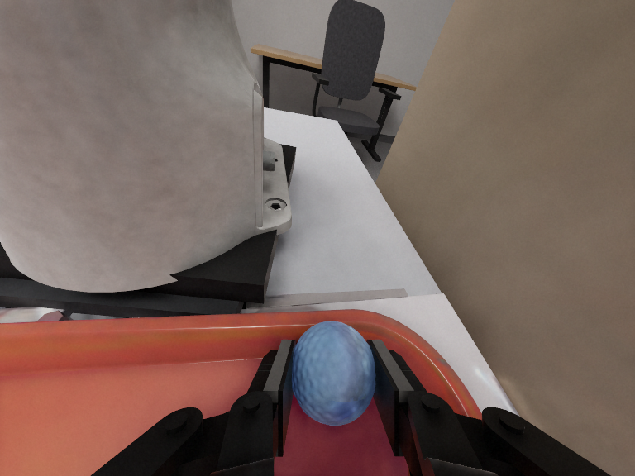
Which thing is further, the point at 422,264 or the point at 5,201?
the point at 422,264

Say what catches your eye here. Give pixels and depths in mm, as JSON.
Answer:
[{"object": "blue ball", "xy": [346, 363], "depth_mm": 80}]

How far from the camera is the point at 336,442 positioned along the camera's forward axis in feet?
0.304

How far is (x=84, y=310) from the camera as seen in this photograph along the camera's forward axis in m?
0.114

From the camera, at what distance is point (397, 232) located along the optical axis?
23.3cm

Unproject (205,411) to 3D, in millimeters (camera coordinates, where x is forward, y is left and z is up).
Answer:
(92, 52, -80)

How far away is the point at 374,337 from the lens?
0.401ft

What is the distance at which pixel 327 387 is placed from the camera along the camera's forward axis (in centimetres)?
7.7

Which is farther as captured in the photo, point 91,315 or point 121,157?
point 91,315

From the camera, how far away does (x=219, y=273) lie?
0.362ft

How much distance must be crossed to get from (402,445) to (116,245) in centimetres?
13.4

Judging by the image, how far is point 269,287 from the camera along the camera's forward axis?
15.4 centimetres

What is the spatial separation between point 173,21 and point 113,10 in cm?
1.5

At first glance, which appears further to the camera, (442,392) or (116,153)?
(442,392)

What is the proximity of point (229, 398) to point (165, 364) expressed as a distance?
0.123 ft

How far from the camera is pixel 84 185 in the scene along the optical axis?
0.236 ft

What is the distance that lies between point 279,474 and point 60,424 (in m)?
0.092

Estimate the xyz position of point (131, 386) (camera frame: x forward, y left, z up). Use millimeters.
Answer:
(93, 87, -69)
